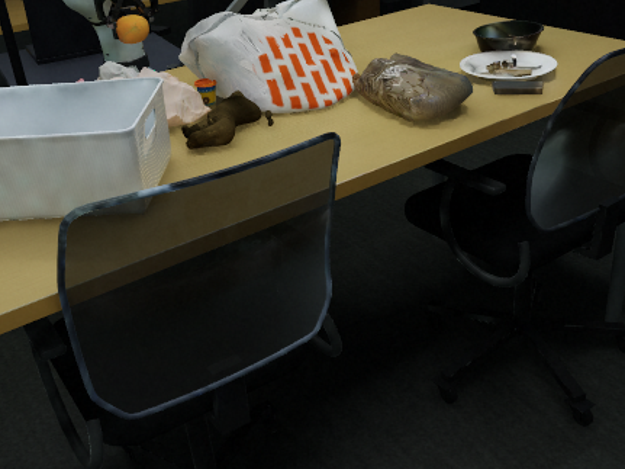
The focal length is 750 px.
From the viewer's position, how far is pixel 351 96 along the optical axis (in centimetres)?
175.2

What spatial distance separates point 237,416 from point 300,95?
71.4 centimetres

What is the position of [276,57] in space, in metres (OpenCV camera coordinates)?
(-0.081, -0.398, 1.695)

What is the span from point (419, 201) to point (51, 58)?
151.5cm

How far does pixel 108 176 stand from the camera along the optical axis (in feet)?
4.10

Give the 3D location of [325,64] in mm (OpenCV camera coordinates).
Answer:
(31, -393, 1741)

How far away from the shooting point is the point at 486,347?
2085mm

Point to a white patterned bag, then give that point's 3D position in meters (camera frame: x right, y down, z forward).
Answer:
[280, 74], at (-0.071, -0.356, 1.680)

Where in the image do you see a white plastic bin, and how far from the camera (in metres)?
(58, 148), 1.220 metres

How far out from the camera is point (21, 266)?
3.834 feet

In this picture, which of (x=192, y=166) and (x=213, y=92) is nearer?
(x=192, y=166)

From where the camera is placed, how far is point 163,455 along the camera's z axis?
6.004 ft

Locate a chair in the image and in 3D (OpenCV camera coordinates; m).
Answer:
(196, 311), at (-0.186, 0.124, 1.213)

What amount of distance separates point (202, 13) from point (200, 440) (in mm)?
2083

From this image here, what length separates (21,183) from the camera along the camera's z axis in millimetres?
1262

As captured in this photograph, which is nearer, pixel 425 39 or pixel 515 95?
pixel 515 95

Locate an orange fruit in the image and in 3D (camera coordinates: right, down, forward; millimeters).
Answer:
(131, 34), at (-412, -456, 1725)

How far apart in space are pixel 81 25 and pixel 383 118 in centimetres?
154.3

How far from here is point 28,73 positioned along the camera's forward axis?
103.60 inches

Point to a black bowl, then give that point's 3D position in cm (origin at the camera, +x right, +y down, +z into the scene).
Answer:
(514, 41), at (50.8, -48.5, 187.8)

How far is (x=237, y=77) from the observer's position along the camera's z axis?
1692 mm

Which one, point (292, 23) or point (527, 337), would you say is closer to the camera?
point (292, 23)
